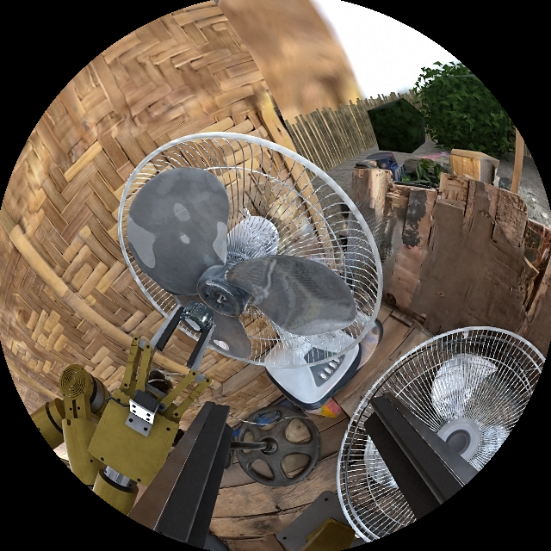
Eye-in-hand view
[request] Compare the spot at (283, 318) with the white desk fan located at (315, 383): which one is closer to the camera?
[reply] spot at (283, 318)
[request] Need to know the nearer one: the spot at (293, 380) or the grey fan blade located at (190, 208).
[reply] grey fan blade located at (190, 208)
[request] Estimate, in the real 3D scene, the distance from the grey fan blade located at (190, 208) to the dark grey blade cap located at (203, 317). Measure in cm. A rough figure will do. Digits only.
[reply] 15
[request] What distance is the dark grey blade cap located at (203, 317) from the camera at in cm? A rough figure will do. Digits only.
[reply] 24
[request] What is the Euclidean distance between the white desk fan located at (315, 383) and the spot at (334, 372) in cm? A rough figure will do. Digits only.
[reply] 6
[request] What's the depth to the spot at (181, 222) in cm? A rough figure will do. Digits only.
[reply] 25
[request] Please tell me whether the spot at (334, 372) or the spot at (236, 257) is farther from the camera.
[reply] spot at (334, 372)
